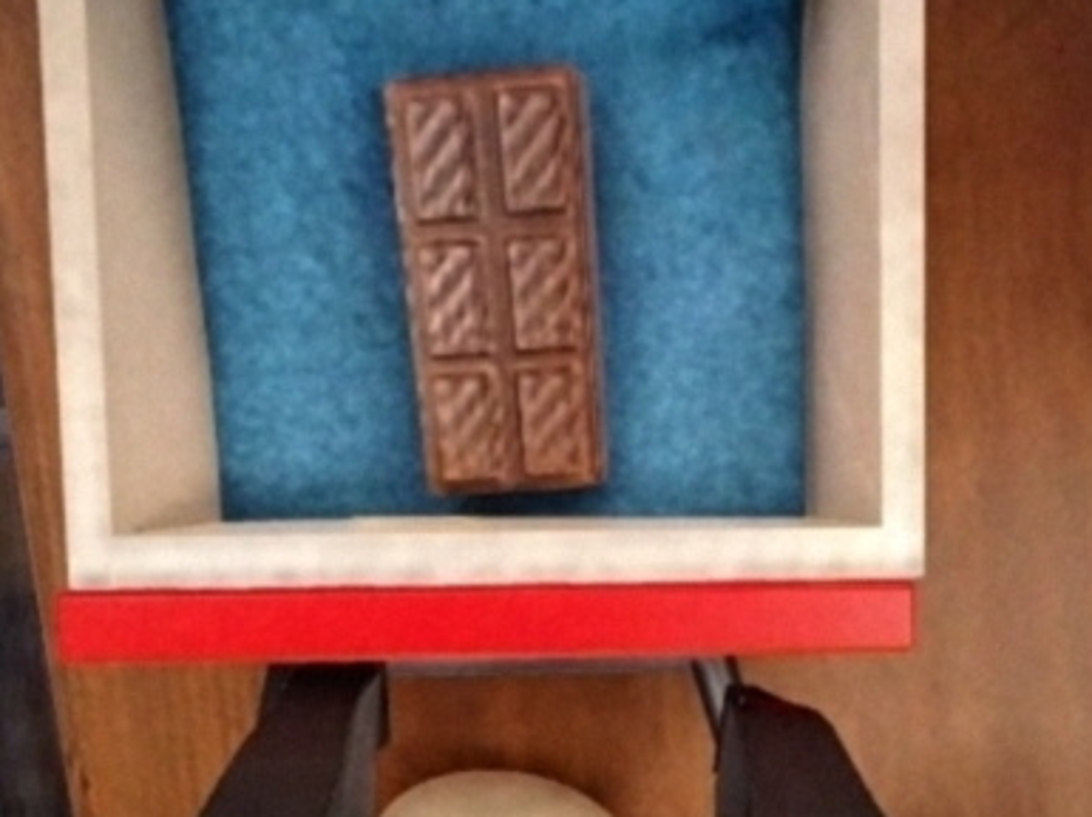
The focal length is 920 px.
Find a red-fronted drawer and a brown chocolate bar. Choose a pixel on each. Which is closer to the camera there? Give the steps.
Red-fronted drawer: at (120, 304), depth ≈ 12.2 cm
Brown chocolate bar: at (486, 409), depth ≈ 14.4 cm
Compare the depths: 12.2 < 14.4
Closer: red-fronted drawer
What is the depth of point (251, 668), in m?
0.20
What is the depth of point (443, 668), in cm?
15.8
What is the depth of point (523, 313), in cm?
14.0
